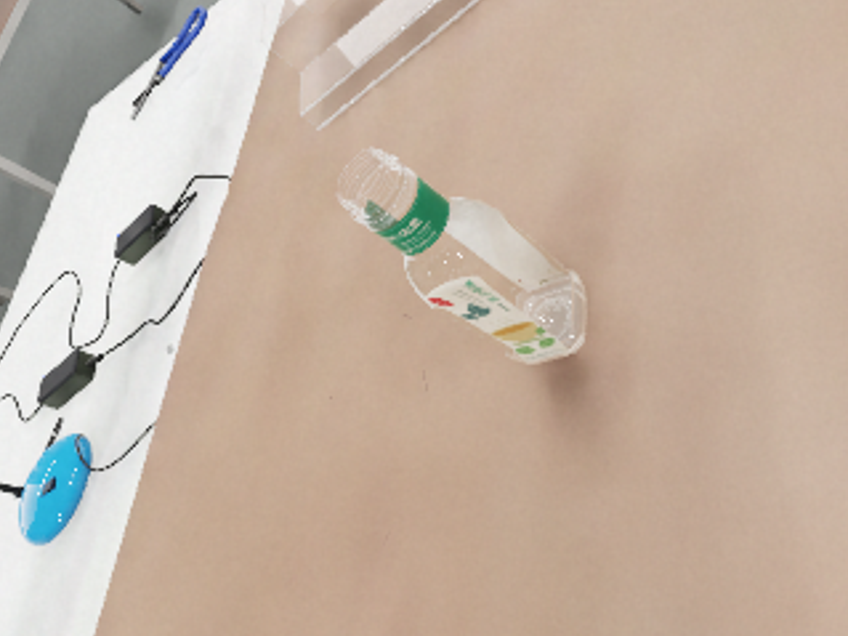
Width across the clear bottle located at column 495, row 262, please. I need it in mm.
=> 75 millimeters.
